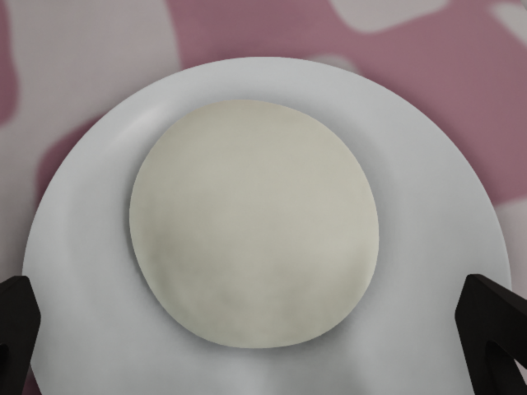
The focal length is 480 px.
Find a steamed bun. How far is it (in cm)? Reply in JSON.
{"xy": [212, 235], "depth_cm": 13.5}
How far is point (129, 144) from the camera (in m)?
0.177
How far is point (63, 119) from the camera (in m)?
0.193
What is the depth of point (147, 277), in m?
0.152
